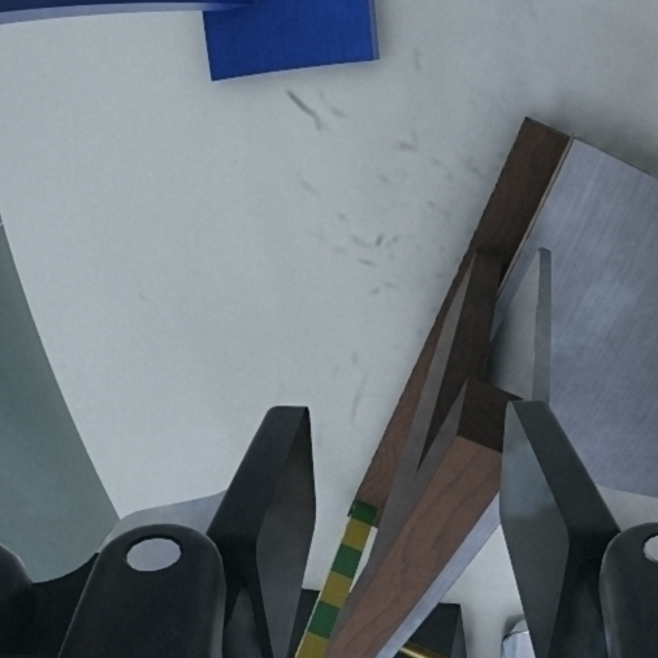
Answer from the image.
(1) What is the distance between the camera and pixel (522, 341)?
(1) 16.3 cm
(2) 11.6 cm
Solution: 1
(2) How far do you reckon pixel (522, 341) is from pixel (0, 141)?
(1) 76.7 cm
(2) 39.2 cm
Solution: 2
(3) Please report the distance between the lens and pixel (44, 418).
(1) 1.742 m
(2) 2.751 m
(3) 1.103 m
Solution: 1
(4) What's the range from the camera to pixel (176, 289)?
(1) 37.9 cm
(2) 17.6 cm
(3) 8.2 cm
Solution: 1
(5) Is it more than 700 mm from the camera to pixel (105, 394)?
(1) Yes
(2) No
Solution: 2
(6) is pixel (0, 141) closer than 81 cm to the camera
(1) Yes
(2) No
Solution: 1
